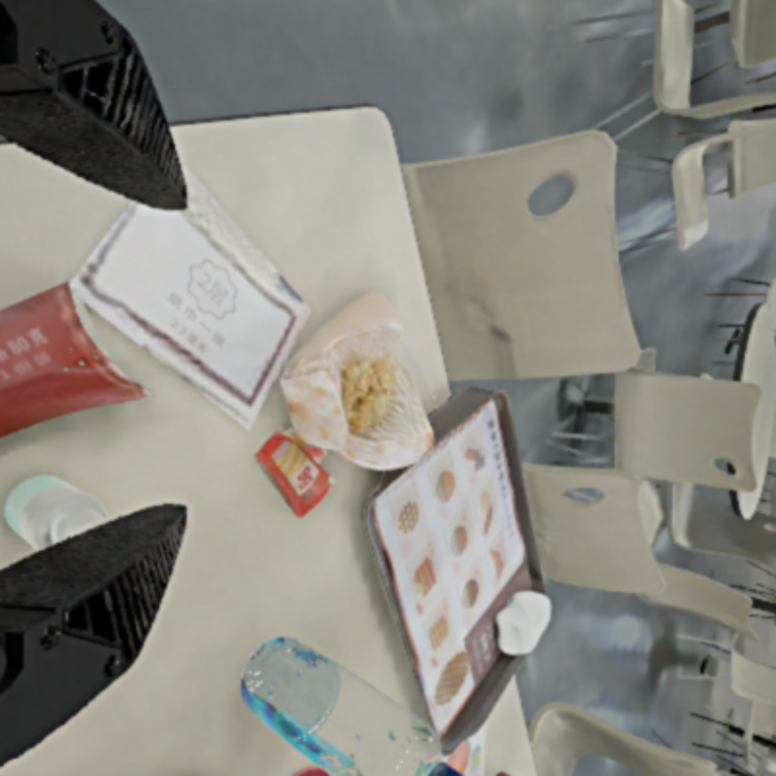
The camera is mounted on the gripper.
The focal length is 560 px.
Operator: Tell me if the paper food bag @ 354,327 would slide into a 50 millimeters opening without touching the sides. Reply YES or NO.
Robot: NO
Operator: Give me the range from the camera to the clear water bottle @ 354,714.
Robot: roughly 404 millimeters
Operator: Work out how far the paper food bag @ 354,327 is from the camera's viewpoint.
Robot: roughly 503 millimeters
